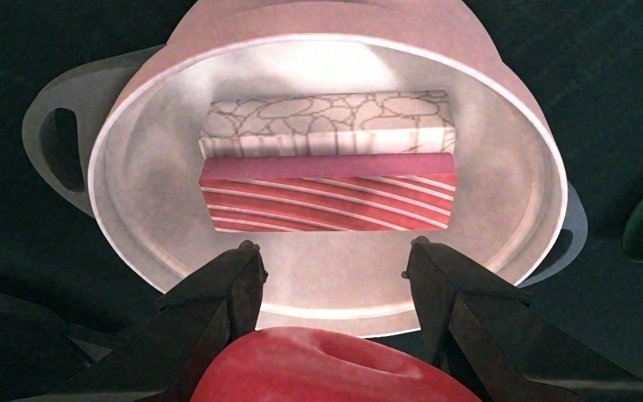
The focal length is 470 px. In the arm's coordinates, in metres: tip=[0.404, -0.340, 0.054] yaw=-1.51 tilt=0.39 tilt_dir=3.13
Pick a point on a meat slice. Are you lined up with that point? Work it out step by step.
Meat slice: pixel (371, 198)
Going straight down, the gripper lands at: (336, 186)
Error right in the picture ≈ 0.011 m
Error up in the picture ≈ -0.005 m
Picture right, in the arm's axes = (cos(yaw), sin(yaw)) = (cos(-1.51), sin(-1.51)) = (0.061, -0.998)
Picture up, in the arm's axes = (-sin(yaw), cos(yaw)) = (0.998, 0.061)
Move = error right · picture right + error up · picture up = 0.011 · (0.061, -0.998) + (-0.005) · (0.998, 0.061) = (-0.004, -0.011) m
New position = tip + move = (0.404, -0.340) + (-0.004, -0.011) = (0.400, -0.351) m
Length of the move = √((-0.004)² + (-0.011)²) = 0.012 m
Lined up (within 0.02 m)? 0.012 < 0.02, so yes
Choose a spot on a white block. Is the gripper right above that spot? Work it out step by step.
White block: pixel (334, 124)
Going straight down, the gripper lands at: (336, 186)
Error right in the picture ≈ -0.001 m
Error up in the picture ≈ 0.011 m
Picture right, in the arm's axes = (cos(yaw), sin(yaw)) = (cos(-1.51), sin(-1.51)) = (0.061, -0.998)
Picture up, in the arm's axes = (-sin(yaw), cos(yaw)) = (0.998, 0.061)
Move = error right · picture right + error up · picture up = -0.001 · (0.061, -0.998) + 0.011 · (0.998, 0.061) = (0.011, 0.002) m
New position = tip + move = (0.404, -0.340) + (0.011, 0.002) = (0.415, -0.338) m
Length of the move = √(0.011² + 0.002²) = 0.011 m
Lined up (within 0.02 m)? 0.011 < 0.02, so yes
